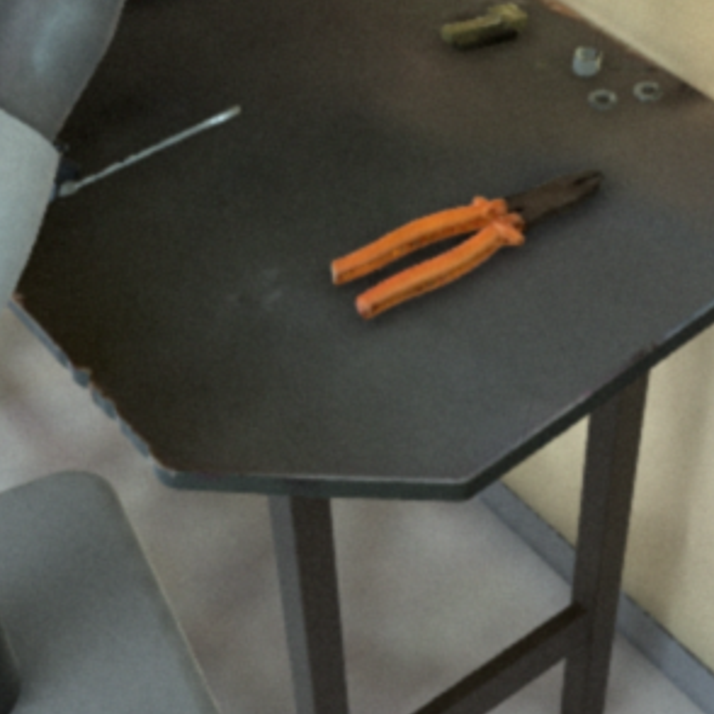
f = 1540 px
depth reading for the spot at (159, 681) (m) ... 1.5
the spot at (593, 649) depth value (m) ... 1.6
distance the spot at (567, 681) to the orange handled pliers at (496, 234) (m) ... 0.8
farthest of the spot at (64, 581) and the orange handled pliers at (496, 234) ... spot at (64, 581)
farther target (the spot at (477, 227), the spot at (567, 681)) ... spot at (567, 681)
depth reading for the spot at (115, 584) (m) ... 1.6
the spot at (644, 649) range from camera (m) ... 1.8
